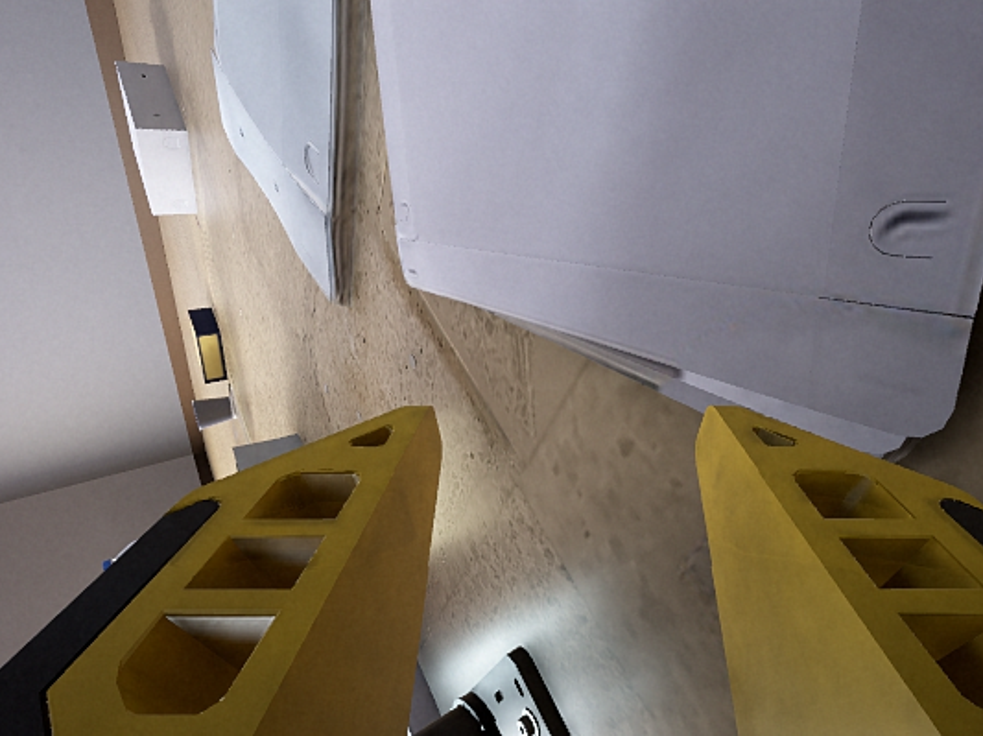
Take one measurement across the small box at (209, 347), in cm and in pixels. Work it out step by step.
Real size ≈ 18.4 cm
Opposite edges: (201, 308), (216, 381)
Size in the image = √((216 - 201)² + (381 - 308)²) = 75 px
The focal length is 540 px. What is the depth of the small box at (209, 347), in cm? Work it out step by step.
Distance from the camera = focal length × real size / size in the image = 540 × 18.4 / 75 = 132.5 cm
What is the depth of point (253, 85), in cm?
42.3
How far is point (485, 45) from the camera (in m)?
0.183
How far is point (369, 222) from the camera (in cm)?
35.6
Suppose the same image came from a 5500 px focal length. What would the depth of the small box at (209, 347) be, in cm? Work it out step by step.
Distance from the camera = focal length × real size / size in the image = 5500 × 18.4 / 75 = 1349.3 cm
